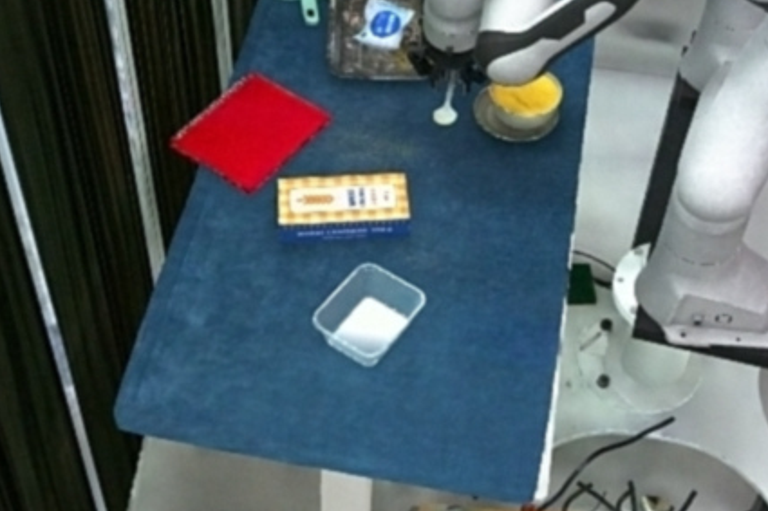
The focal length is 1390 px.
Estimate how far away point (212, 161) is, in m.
2.274
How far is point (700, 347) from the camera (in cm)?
202.2
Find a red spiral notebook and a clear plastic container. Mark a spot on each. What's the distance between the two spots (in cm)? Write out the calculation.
Red spiral notebook: pixel (250, 150), depth ≈ 228.9 cm
Clear plastic container: pixel (356, 302), depth ≈ 209.7 cm
Offset in the image plane ≈ 29.8 cm
Depth offset = 228.9 - 209.7 = 19.2 cm
Straight-line distance = √(offset in the image plane² + depth offset²) = √(29.8² + 19.2²) = 35.4 cm
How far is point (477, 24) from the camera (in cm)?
189.8
